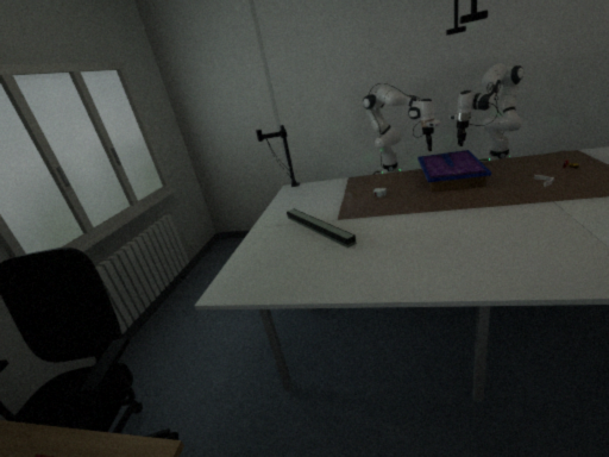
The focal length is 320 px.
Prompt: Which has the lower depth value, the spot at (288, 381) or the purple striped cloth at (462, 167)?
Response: spot at (288, 381)

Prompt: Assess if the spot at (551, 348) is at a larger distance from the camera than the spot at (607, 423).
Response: Yes

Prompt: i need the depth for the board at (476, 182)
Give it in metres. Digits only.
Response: 1.99

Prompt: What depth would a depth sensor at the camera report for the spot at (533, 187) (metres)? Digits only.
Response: 1.86

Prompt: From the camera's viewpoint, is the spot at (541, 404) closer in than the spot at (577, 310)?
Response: Yes

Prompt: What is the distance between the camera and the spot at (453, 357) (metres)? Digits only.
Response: 1.83

